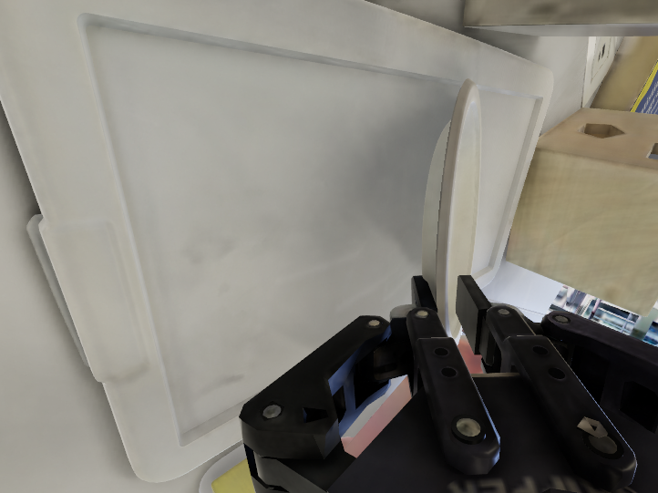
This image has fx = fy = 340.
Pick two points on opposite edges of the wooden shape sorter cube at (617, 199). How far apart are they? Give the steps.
Actual size ≈ 18.7 cm
Endpoints: (581, 291), (652, 114)
Size in the image = √((652 − 581)² + (291 − 114)²) = 191 px
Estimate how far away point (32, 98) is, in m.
0.080
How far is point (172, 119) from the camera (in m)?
0.106
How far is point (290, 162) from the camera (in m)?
0.142
